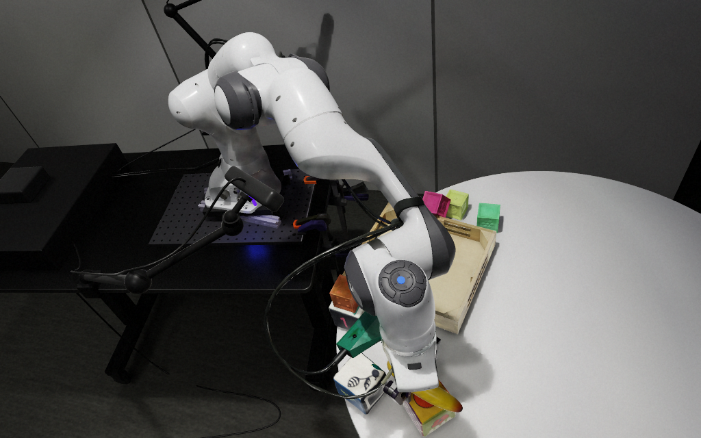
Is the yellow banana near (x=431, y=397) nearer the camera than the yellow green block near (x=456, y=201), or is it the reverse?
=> The yellow banana
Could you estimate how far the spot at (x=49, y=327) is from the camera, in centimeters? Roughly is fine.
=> 222 cm
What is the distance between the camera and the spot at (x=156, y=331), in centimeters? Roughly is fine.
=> 212 cm
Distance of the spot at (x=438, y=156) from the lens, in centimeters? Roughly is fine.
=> 224 cm
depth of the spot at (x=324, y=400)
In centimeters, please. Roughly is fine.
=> 180 cm
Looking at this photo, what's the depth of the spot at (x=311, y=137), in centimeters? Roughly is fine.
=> 77 cm
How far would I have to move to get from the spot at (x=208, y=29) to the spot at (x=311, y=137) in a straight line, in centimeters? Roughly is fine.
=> 156 cm
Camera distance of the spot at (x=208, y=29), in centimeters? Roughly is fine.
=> 206 cm
